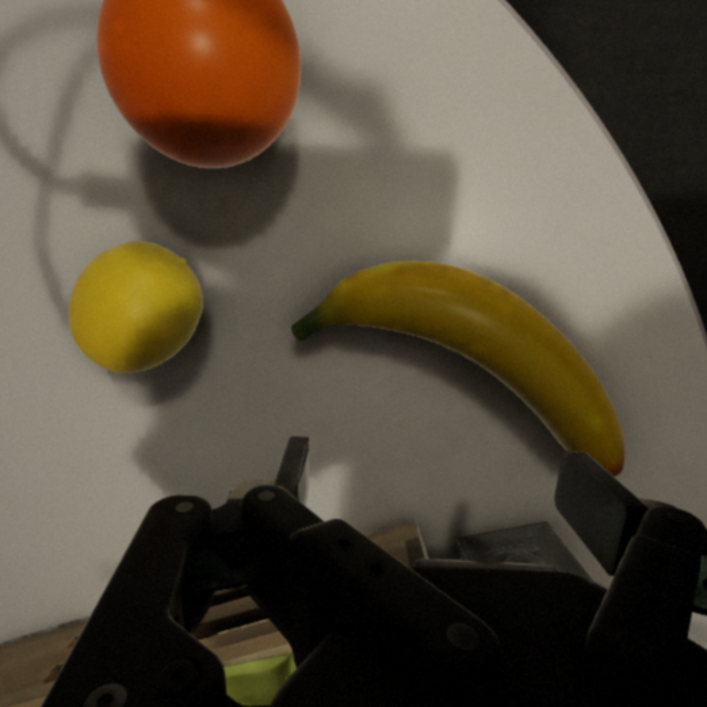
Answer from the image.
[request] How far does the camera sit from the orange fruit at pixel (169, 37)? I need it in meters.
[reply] Estimated at 0.145 meters.
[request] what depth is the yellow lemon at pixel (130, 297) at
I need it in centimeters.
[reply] I'd say 18.2 centimeters.
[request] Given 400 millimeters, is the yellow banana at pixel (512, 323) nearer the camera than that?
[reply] Yep
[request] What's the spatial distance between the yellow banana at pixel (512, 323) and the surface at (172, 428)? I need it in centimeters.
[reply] Looks like 18.5 centimeters.
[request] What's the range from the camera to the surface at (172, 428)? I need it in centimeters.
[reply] It's 25.0 centimeters away.
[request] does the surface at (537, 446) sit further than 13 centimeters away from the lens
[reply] Yep
